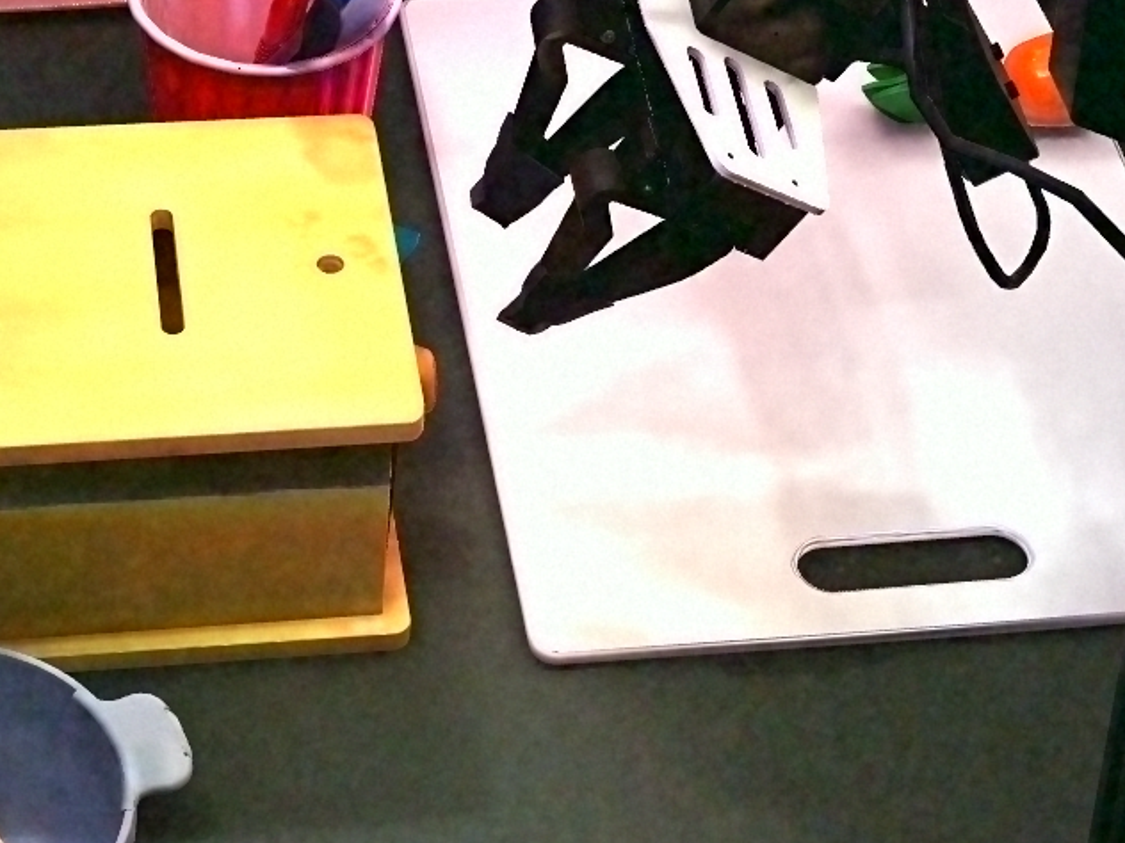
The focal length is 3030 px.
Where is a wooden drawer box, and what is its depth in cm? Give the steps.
Position in the image: (251, 436)
Edges: (175, 122), (199, 663)
Size in pixels = √((199 - 175)² + (663 - 122)²) = 542 px
Real size ≈ 18.2 cm
Depth = focal length × real size / size in pixels = 3030 × 18.2 / 542 = 101.7 cm
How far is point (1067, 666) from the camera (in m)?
1.02
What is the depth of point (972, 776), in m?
0.99
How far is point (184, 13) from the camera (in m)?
1.12
